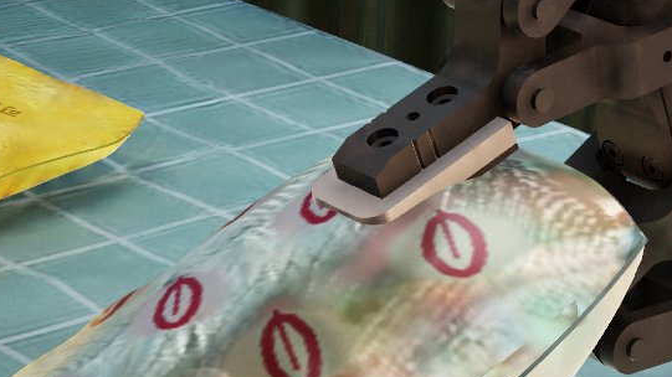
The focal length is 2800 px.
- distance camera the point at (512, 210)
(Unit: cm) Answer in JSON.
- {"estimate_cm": 54.0}
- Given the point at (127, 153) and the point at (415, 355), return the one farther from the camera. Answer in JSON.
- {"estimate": "point at (127, 153)"}
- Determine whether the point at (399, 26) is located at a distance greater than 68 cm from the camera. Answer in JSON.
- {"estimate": true}
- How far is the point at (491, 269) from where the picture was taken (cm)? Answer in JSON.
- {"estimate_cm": 52.6}
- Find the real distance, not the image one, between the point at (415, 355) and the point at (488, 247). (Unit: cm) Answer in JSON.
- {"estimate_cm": 3.0}
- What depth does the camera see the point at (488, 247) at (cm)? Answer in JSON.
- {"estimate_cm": 53.1}
